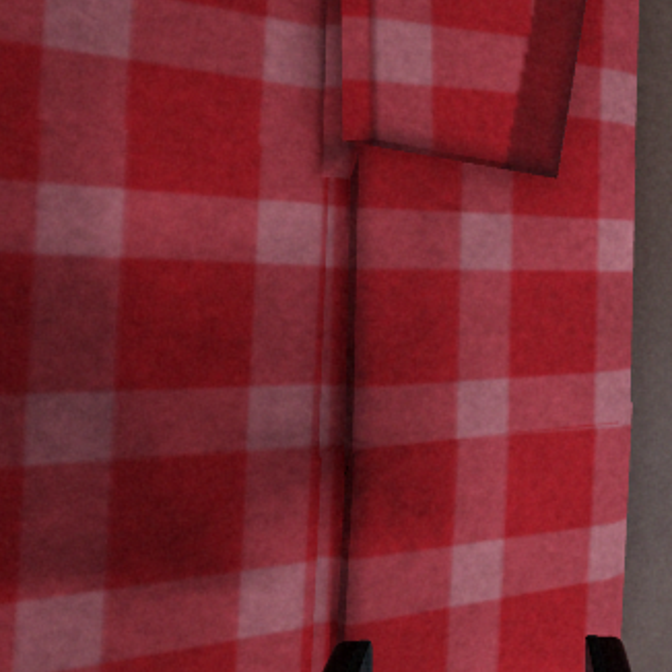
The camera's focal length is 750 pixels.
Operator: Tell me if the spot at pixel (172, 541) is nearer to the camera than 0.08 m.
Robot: No.
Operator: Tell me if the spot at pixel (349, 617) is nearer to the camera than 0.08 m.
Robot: No.
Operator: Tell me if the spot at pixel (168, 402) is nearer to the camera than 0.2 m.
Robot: Yes.
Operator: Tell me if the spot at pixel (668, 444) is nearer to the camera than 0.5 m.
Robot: Yes.
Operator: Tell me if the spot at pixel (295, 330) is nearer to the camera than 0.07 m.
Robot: No.
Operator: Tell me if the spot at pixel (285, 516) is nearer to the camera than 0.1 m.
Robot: No.
